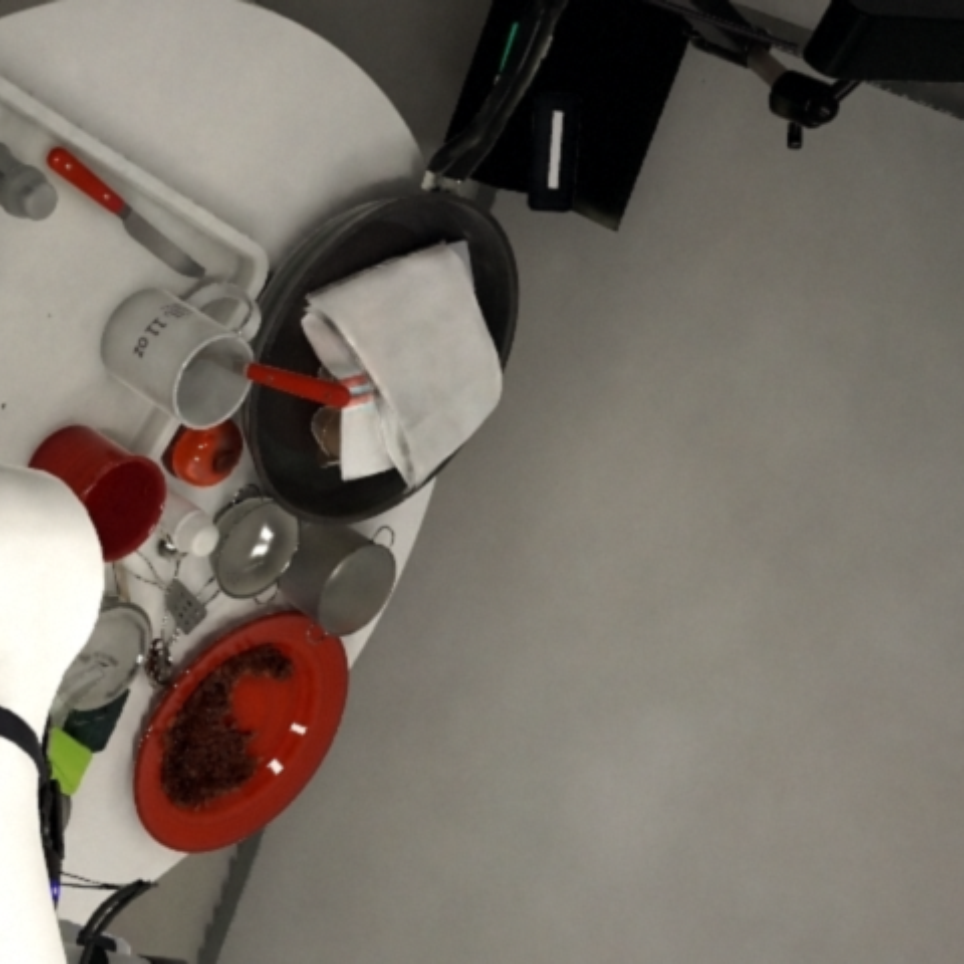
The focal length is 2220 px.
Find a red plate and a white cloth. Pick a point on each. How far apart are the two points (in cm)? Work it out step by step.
Red plate: at (298, 707), depth ~ 214.4 cm
White cloth: at (396, 356), depth ~ 189.9 cm
Gap across the image ~ 33.4 cm
Depth gap = 214.4 - 189.9 = 24.5 cm
Distance = sqrt(gap across the image**2 + depth gap**2) = sqrt(33.4**2 + 24.5**2) = 41.4 cm
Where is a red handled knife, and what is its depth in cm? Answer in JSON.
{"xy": [63, 159], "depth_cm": 164.0}
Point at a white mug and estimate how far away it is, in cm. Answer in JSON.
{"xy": [145, 336], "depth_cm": 172.6}
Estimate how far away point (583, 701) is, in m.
2.159
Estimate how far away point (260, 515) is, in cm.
197.3
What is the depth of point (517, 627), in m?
2.219
